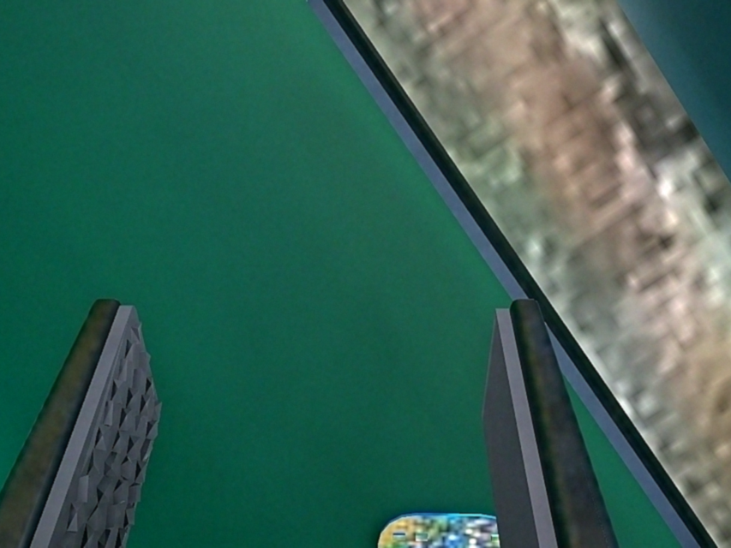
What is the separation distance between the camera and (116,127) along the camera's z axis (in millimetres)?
195

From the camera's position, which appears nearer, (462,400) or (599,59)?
(599,59)

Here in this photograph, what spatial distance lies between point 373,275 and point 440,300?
0.060 feet

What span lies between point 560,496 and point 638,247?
11.5 centimetres

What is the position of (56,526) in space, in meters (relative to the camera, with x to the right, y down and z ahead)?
(-0.035, 0.028, 0.090)

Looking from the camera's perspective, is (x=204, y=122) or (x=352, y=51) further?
(x=352, y=51)

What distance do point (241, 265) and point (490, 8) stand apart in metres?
0.09

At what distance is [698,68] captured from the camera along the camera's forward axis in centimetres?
18.6

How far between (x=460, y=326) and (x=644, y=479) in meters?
0.84

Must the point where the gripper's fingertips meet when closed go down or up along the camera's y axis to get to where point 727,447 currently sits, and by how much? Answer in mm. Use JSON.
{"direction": "down", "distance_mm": 30}

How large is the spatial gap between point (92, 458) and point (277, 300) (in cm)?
10.4

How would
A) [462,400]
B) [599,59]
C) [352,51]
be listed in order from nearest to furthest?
[599,59], [462,400], [352,51]

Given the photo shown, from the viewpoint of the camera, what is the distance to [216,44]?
191 mm

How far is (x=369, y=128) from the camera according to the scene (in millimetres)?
195

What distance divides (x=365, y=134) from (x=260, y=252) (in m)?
0.04

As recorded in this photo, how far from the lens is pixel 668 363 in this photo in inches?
7.82

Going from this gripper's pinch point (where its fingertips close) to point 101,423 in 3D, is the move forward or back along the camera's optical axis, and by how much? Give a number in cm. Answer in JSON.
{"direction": "back", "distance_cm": 2.2}

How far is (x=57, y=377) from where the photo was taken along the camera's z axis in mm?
107

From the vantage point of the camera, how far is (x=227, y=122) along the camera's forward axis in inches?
7.66

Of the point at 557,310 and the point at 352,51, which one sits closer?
the point at 557,310

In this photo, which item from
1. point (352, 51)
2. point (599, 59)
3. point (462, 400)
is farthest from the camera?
point (352, 51)

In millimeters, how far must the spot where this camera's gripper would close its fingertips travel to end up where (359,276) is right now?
75

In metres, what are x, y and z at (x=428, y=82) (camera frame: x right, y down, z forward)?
(0.015, -0.045, 0.187)

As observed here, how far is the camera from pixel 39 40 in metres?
0.19

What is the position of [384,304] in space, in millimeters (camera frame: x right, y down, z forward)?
(5, 8, 203)

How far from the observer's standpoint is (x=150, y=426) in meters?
0.13

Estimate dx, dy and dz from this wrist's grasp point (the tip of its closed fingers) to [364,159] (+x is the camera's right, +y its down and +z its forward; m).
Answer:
(0.007, -0.042, 0.069)
